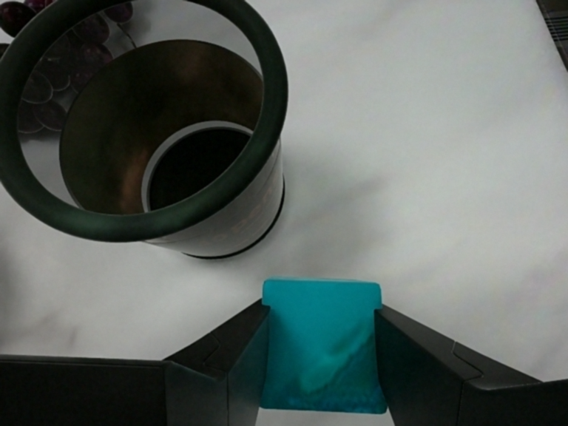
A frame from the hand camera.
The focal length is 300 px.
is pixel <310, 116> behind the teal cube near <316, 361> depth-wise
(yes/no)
yes
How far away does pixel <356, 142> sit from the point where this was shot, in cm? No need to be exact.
19
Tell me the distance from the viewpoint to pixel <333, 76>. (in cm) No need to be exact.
20
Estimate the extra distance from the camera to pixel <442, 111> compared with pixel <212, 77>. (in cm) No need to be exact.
5
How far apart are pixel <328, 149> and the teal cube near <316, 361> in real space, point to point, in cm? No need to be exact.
13
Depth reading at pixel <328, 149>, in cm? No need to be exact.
19
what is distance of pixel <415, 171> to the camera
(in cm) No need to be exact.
18
